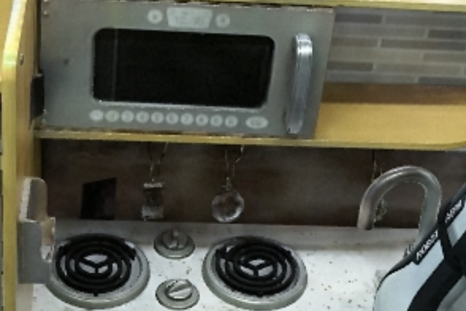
The estimated depth of the hanging utensil located at (233, 207) from the camera is 1.37 metres.
The object referred to as the microwave door located at (100, 35) is roughly 0.31 metres long.
The picture puts the microwave door located at (100, 35) at a depth of 1.13 metres.
